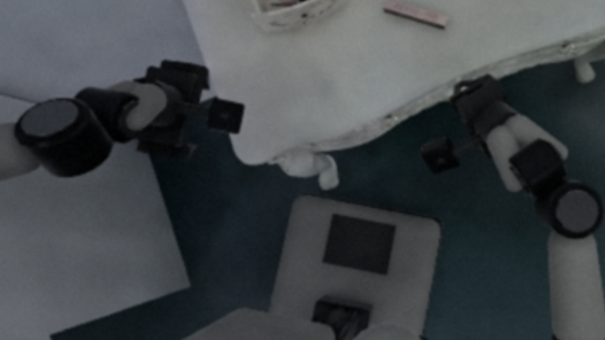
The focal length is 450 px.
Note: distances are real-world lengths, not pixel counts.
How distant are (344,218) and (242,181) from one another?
0.465 m

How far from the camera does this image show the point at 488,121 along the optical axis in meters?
0.537

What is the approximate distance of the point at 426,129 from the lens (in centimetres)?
155.9

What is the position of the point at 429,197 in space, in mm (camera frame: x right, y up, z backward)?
(444, -98, -1539)

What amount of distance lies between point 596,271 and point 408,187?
1.118 meters

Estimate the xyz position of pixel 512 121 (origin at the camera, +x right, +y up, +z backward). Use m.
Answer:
(0.256, 0.059, -0.514)

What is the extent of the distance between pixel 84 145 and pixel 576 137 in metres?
1.457

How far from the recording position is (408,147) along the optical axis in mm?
1572

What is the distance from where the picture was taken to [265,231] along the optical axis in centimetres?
169.3

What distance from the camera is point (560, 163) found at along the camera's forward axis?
1.532 ft

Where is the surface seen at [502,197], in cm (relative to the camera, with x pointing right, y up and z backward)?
(68.8, -10.0, -146.8)

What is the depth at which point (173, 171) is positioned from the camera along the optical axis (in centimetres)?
180.1

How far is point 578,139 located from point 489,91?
1.111m

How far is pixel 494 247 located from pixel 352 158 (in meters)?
0.585

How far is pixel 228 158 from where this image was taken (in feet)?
5.742

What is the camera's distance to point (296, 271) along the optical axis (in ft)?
4.772

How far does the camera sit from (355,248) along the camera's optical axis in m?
1.401
